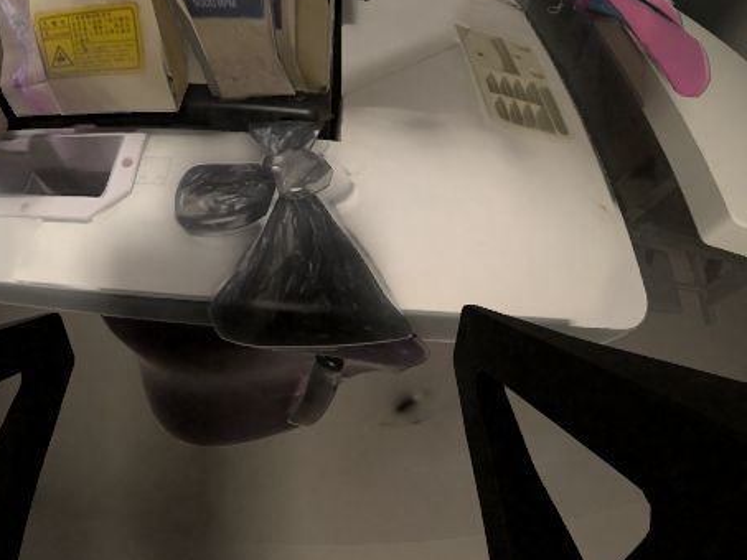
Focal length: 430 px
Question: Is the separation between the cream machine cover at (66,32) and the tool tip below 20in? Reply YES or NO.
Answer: YES

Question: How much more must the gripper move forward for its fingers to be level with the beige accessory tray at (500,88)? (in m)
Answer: approximately 0.310m

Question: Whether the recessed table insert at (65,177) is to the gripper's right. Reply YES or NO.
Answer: NO

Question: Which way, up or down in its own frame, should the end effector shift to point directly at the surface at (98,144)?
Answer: up

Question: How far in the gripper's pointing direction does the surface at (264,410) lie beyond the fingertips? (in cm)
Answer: approximately 23.7cm

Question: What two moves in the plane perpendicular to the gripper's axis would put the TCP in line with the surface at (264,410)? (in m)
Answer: 0.043m to the left / 0.253m down

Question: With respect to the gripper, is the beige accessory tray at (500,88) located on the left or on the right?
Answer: right

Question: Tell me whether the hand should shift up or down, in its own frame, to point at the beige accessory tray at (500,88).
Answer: up

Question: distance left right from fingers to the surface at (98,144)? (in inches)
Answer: 5.4in to the left

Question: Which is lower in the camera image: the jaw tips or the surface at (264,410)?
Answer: the surface at (264,410)

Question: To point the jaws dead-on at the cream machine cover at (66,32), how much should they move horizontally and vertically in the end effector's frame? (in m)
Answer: 0.129m to the left / 0.092m up

